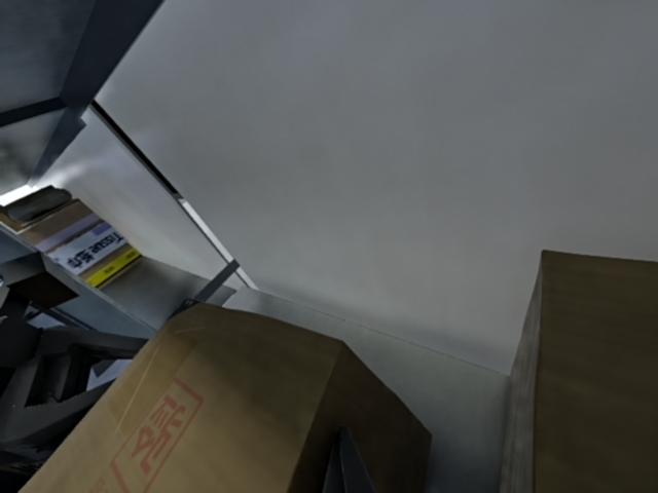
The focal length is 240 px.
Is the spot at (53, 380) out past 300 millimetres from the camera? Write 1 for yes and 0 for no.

0

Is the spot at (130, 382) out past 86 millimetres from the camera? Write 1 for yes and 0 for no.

1

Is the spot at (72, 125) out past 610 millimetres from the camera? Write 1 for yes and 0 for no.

0

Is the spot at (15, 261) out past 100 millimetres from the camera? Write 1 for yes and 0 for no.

1

